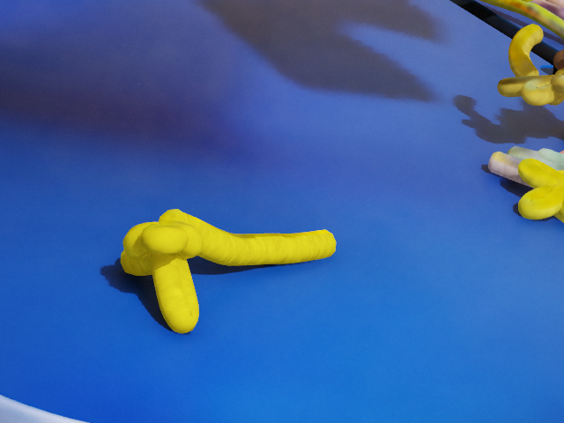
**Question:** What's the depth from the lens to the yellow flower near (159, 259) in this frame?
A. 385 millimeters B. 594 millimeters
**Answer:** A

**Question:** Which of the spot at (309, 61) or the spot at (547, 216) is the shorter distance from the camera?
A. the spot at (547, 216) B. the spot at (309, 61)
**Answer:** A

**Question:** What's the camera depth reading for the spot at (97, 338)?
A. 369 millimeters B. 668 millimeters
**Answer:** A

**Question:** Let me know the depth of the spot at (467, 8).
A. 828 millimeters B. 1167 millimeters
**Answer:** A

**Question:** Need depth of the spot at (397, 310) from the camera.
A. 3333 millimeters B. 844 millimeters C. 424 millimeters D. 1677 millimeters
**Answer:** C

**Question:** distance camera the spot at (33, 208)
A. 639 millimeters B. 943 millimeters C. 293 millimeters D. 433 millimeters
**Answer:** D

